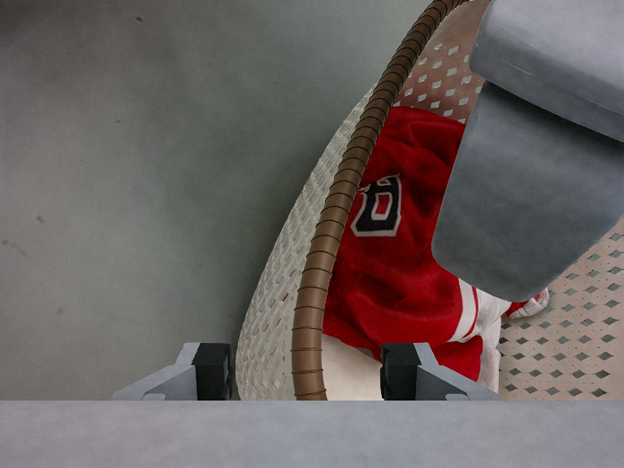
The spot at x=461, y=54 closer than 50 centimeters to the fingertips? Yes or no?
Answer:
yes
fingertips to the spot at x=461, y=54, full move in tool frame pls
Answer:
right by 9.8 centimeters / up by 10.6 centimeters / forward by 20.8 centimeters
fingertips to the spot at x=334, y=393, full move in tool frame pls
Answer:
right by 1.6 centimeters / down by 10.8 centimeters / forward by 15.5 centimeters
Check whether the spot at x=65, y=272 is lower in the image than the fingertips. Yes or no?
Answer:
no
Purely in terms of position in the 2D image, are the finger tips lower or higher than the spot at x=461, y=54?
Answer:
lower
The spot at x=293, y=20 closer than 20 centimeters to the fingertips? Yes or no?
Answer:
no
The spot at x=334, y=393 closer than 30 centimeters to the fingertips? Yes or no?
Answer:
yes
